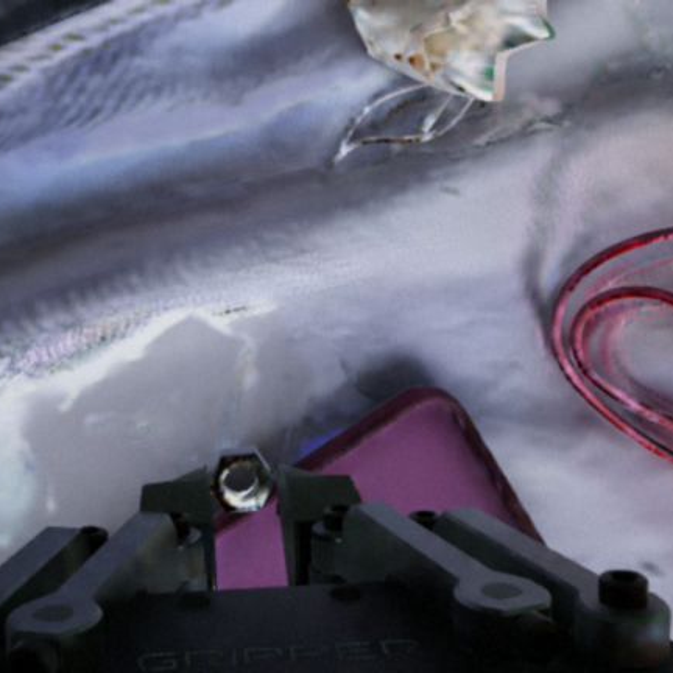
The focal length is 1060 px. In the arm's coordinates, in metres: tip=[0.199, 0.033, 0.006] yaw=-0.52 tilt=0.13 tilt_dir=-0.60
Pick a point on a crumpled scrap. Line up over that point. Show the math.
Crumpled scrap: at (471, 61)
Going straight down, the gripper lands at: (207, 418)
Offset right in the picture ≈ 0.065 m
Offset up in the picture ≈ 0.089 m
Picture right, in the arm's axes = (cos(yaw), sin(yaw)) = (cos(-0.52), sin(-0.52)) = (0.868, -0.497)
Picture up, in the arm's axes = (-sin(yaw), cos(yaw)) = (0.497, 0.868)
Move = offset right × picture right + offset up × picture up = 0.065 × (0.868, -0.497) + 0.089 × (0.497, 0.868) = (0.101, 0.045) m
New position = tip + move = (0.199, 0.033) + (0.101, 0.045) = (0.300, 0.078) m
Distance to move = √(0.101² + 0.045²) = 0.111 m
Lined up before moving (within 0.02 m)? 0.111 ≥ 0.02, so no
